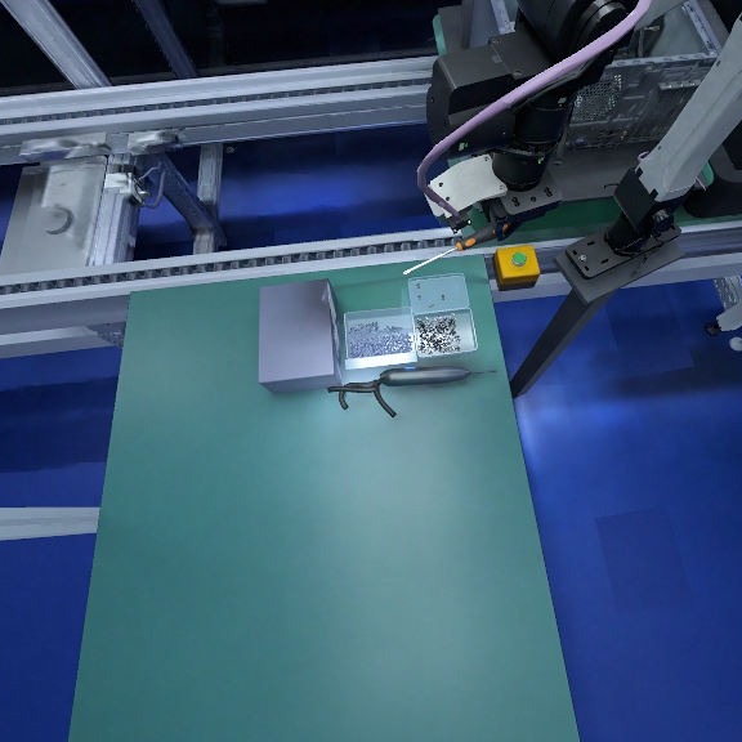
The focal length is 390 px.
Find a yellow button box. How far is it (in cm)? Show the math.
Pixel: (517, 278)
Edge pixels: (493, 270), (538, 265)
Size in the image = √((538 − 493)² + (270 − 265)²) = 45 px
True size ≈ 9.1 cm
Distance = focal length × true size ÷ size in the image = 390 × 9.1 ÷ 45 = 78.9 cm
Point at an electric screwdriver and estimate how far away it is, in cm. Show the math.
Pixel: (432, 378)
Edge pixels: (380, 378), (497, 370)
Size in the image = √((497 − 380)² + (378 − 370)²) = 117 px
True size ≈ 21.8 cm
Distance = focal length × true size ÷ size in the image = 390 × 21.8 ÷ 117 = 72.7 cm
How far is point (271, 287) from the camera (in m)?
0.73
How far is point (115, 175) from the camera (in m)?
1.06
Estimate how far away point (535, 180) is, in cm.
40.9
